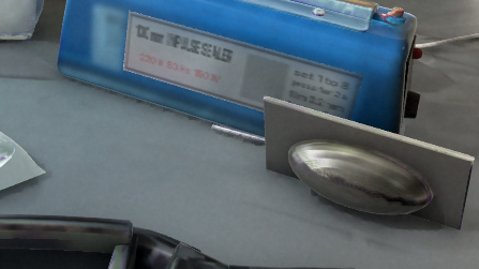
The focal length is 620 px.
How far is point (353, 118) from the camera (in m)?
0.342
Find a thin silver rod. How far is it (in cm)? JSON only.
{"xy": [238, 133], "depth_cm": 36.7}
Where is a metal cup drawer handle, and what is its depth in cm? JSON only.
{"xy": [384, 183], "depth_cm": 30.2}
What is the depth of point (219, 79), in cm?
36.3
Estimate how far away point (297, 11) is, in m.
0.341
